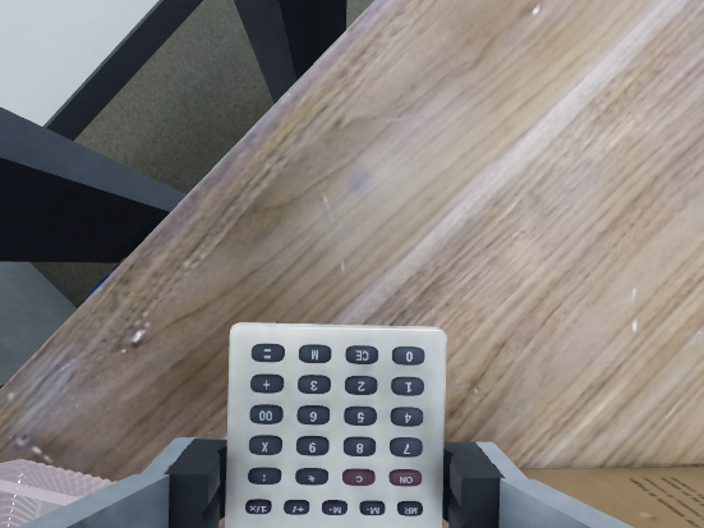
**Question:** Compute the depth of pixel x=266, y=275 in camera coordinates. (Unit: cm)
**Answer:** 16.5

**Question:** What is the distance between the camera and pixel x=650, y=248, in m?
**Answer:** 0.176

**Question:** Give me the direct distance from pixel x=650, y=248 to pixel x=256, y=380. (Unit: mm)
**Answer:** 215

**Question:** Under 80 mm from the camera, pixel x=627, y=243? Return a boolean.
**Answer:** false

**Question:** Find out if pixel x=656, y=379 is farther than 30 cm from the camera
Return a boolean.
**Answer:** false

